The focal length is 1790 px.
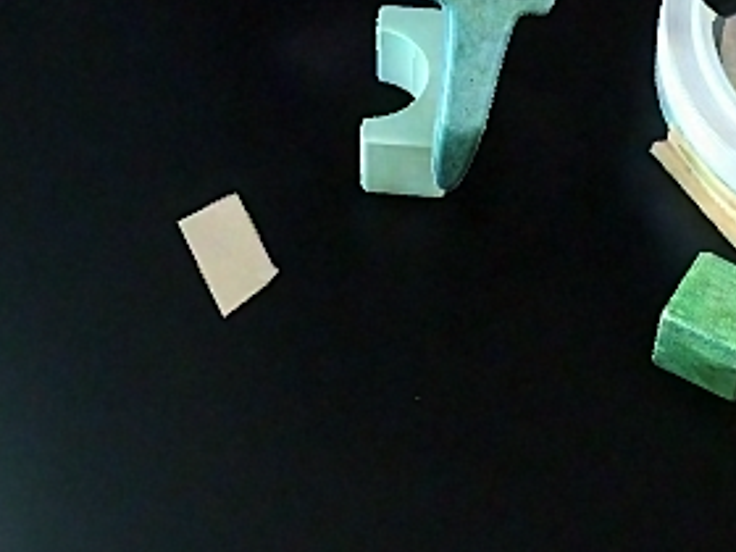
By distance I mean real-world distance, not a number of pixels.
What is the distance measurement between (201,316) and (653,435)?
15.0 cm

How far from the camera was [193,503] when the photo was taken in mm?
542

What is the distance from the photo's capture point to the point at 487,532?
21.06 inches

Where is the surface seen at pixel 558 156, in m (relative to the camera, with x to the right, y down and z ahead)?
(0.066, -0.041, 0.618)

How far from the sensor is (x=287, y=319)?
1.906ft

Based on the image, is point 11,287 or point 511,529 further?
point 11,287

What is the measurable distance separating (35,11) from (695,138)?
0.247 m

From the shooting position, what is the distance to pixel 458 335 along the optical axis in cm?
57.6

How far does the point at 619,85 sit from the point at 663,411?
13.5 centimetres

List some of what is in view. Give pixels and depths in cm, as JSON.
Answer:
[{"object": "green block", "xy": [711, 343], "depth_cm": 54.1}]

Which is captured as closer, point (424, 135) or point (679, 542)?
point (679, 542)

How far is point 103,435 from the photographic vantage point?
557mm

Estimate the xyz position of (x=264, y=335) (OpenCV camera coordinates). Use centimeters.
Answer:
(-3.4, 1.9, 57.8)

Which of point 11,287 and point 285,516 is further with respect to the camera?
point 11,287

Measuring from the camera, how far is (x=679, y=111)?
0.598 m

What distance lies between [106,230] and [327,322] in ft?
0.277

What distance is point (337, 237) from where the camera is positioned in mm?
600

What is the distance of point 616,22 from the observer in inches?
25.75
